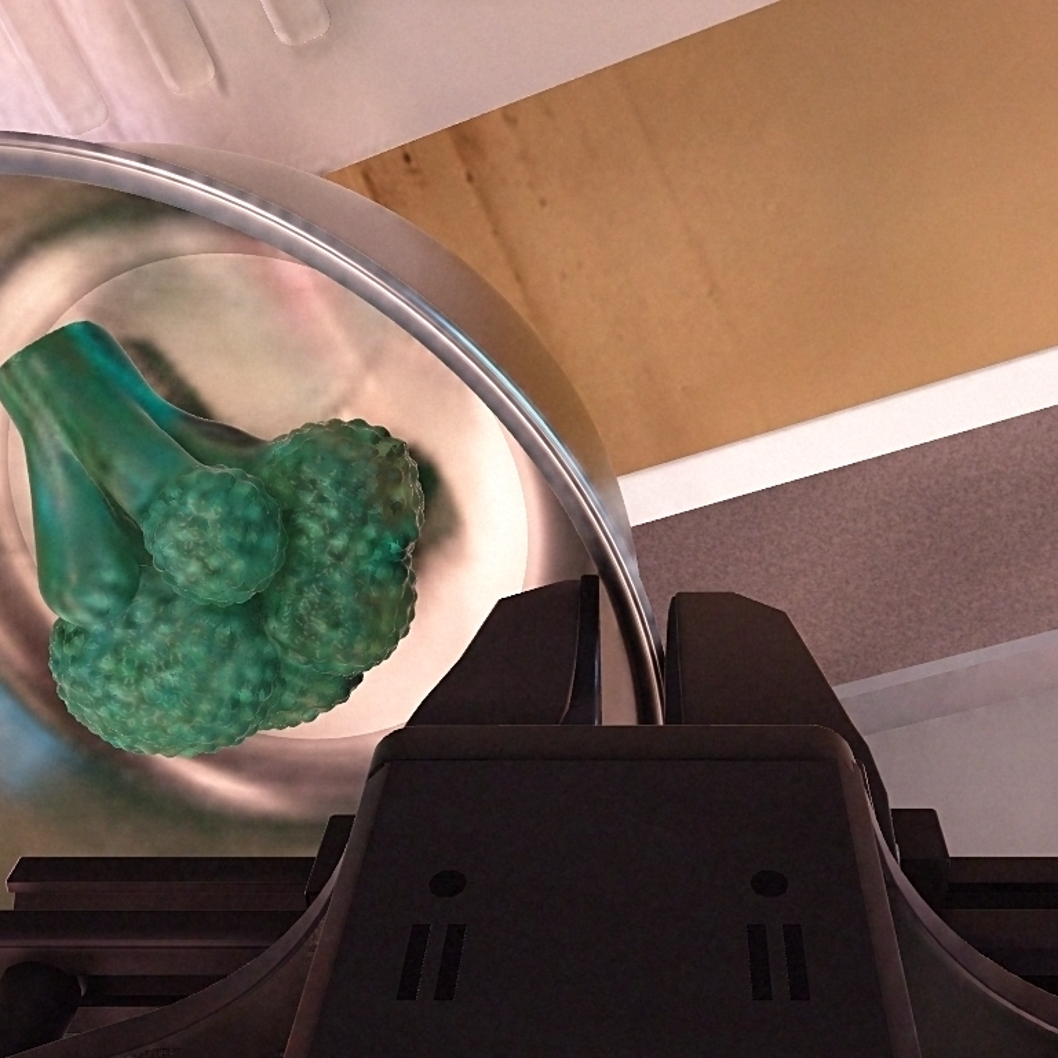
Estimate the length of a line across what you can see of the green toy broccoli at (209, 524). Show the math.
True span ~ 4.3 cm
Edge pixels: (36, 559), (418, 482)
Span in pixels = sqrt((418 - 36)**2 + (559 - 482)**2) = 390 px
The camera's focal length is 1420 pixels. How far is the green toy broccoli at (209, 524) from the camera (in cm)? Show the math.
Depth = focal length * true span / span in pixels = 1420 * 4.3 / 390 = 15.7 cm
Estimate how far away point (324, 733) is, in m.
0.203
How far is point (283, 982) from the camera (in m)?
0.085
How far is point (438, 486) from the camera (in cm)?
18.4
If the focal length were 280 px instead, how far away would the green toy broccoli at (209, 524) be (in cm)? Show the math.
Depth = focal length * true span / span in pixels = 280 * 4.3 / 390 = 3.1 cm
